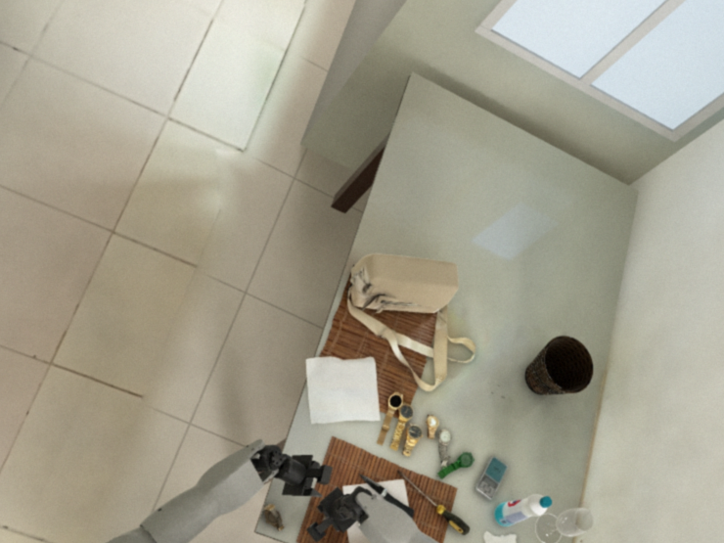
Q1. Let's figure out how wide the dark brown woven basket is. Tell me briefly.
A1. Just about 0.2 m.

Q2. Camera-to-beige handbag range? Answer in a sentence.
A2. I'd say 3.1 m.

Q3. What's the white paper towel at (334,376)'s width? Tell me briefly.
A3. The white paper towel at (334,376): about 0.2 m.

